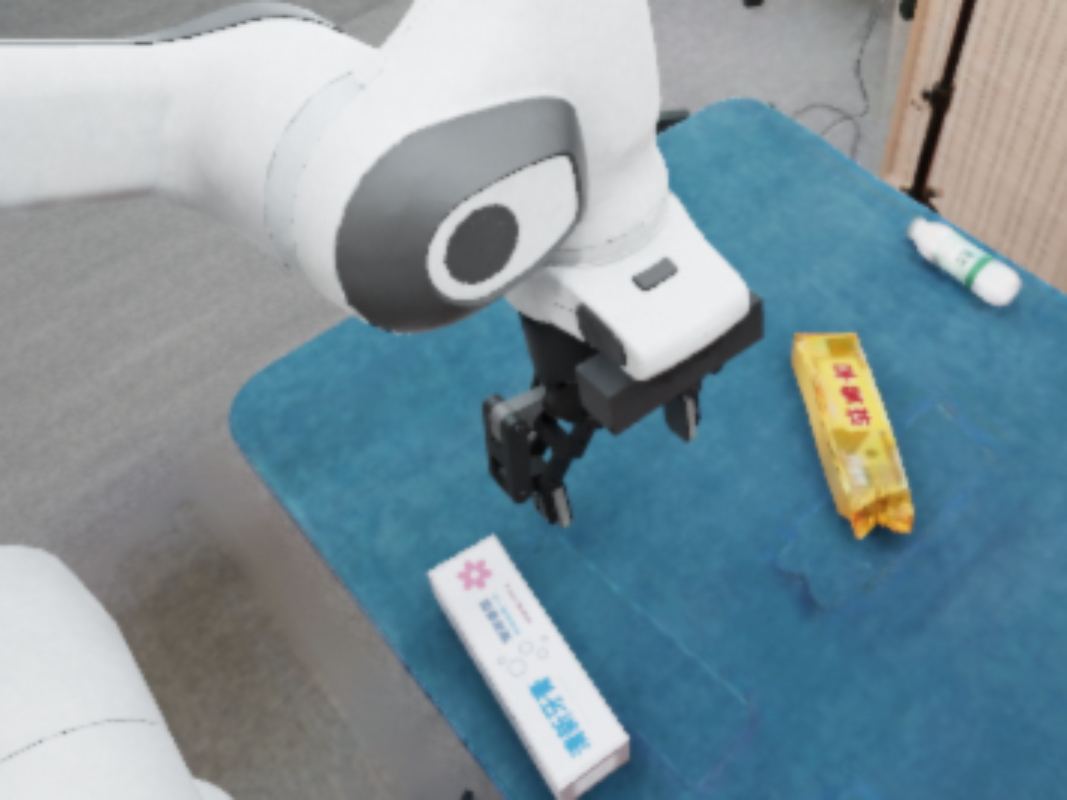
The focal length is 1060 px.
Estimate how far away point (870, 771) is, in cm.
76.0
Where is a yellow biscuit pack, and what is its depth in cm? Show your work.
Location: (849, 405)
Edges: (817, 443), (889, 421)
Apparent span = √((889 - 817)² + (443 - 421)²) = 75 px
Physical span ≈ 6.4 cm
Depth = focal length × physical span / apparent span = 1060 × 6.4 / 75 = 90.5 cm
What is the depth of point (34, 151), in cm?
37.4
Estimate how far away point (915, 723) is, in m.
0.782
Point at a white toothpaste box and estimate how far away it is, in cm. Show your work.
Location: (573, 708)
Edges: (462, 551), (599, 779)
Apparent span = √((599 - 462)² + (779 - 551)²) = 266 px
Physical span ≈ 19.7 cm
Depth = focal length × physical span / apparent span = 1060 × 19.7 / 266 = 78.5 cm
